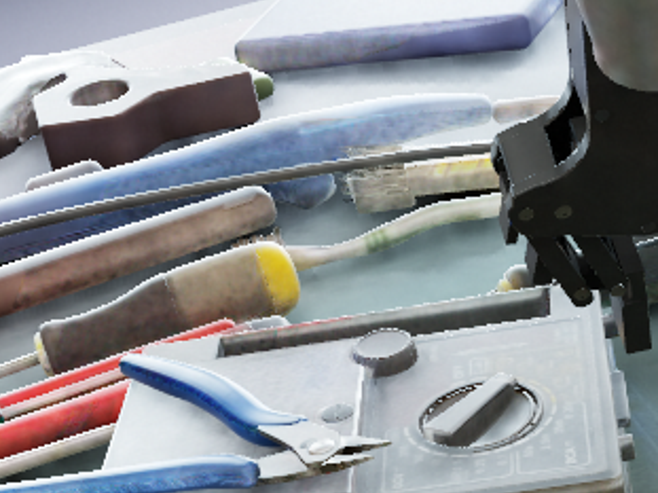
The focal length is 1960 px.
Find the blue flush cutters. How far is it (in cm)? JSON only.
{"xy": [254, 420], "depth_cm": 58.1}
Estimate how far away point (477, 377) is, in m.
0.604
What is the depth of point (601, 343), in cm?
61.0
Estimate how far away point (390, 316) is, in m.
0.657
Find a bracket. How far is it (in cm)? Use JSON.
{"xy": [157, 111], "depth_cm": 93.8}
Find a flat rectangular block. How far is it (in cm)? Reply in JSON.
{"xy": [394, 7], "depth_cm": 101.0}
